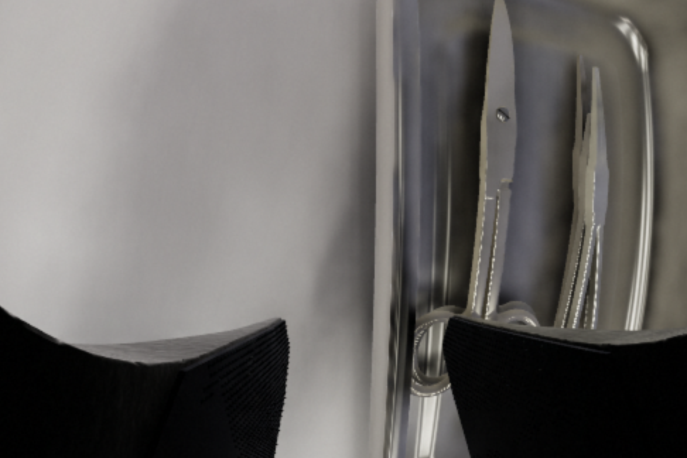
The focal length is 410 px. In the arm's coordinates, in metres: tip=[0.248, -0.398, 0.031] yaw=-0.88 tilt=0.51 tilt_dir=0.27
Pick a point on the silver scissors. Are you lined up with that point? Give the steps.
Silver scissors: at (482, 280)
Spot straight below the gripper: (340, 283)
Error right in the picture ≈ 0.041 m
Error up in the picture ≈ 0.001 m
Picture right, in the arm's axes = (cos(yaw), sin(yaw)) = (cos(-0.88), sin(-0.88)) = (0.637, -0.771)
Picture up, in the arm's axes = (-sin(yaw), cos(yaw)) = (0.771, 0.637)
Move = error right * picture right + error up * picture up = 0.041 * (0.637, -0.771) + 0.001 * (0.771, 0.637) = (0.027, -0.031) m
Target = tip + move = (0.248, -0.398) + (0.027, -0.031) = (0.275, -0.429) m
Length of the move = sqrt(0.027^2 + (-0.031)^2) = 0.041 m
Lined up (within 0.02 m)? 0.041 >= 0.02, so no
